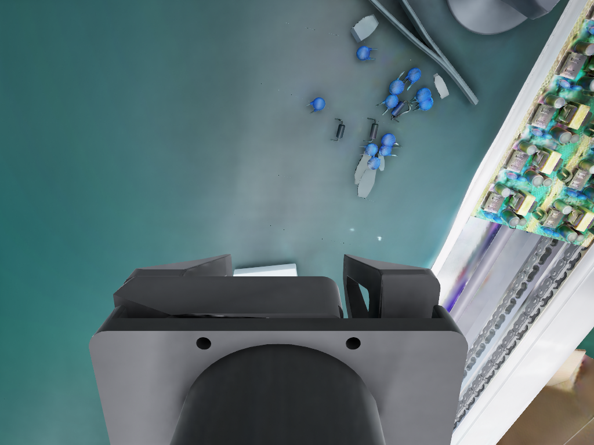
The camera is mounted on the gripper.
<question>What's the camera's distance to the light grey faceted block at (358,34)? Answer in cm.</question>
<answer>21.4 cm</answer>
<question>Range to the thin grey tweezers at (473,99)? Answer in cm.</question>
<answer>22.7 cm</answer>
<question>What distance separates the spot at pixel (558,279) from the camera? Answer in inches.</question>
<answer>12.6 in</answer>
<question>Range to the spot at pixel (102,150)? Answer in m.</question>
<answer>0.247 m</answer>
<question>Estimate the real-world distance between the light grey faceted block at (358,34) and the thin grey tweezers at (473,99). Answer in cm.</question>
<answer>7.5 cm</answer>
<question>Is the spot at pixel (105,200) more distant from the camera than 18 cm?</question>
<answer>yep</answer>
